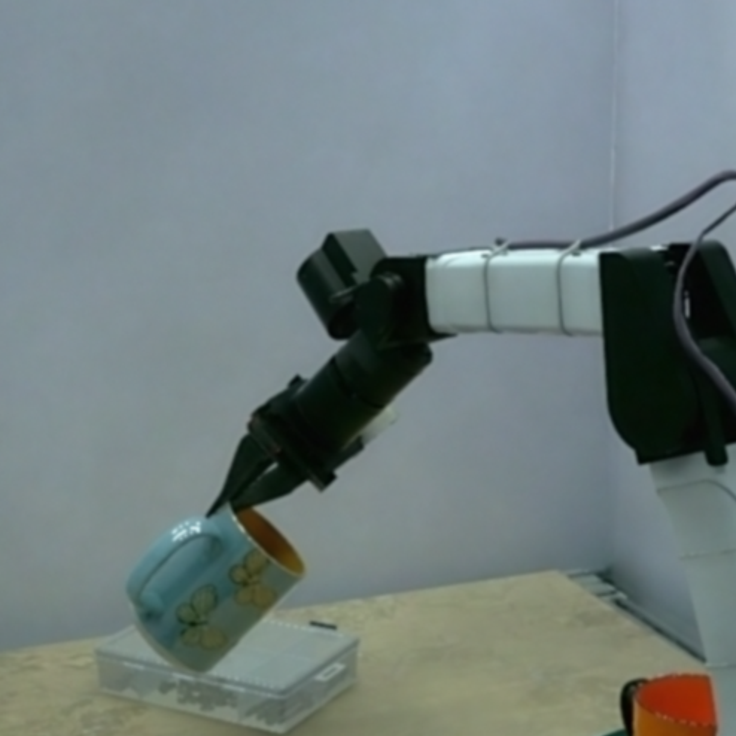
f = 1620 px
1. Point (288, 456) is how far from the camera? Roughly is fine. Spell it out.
One hundred twenty-two centimetres.
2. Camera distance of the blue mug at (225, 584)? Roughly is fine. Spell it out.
One hundred twenty-one centimetres.
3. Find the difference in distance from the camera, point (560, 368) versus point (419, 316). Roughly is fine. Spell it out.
Sixty-one centimetres.
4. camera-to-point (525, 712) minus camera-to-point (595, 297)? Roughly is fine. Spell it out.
Forty centimetres.
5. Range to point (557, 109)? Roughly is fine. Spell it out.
One hundred sixty-eight centimetres.
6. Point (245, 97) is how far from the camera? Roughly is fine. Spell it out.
One hundred fifty-six centimetres.
